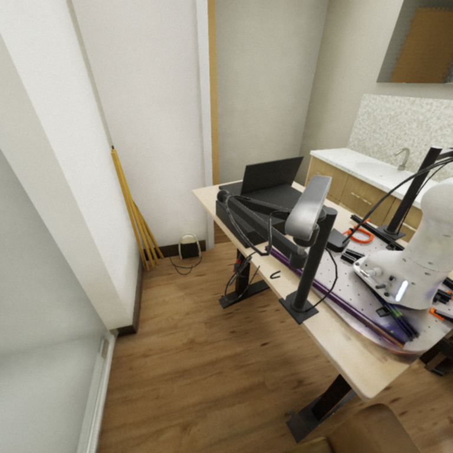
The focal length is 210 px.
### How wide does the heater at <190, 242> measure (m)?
~0.18 m.

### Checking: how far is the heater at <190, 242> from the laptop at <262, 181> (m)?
~1.00 m.

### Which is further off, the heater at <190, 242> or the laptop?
The heater.

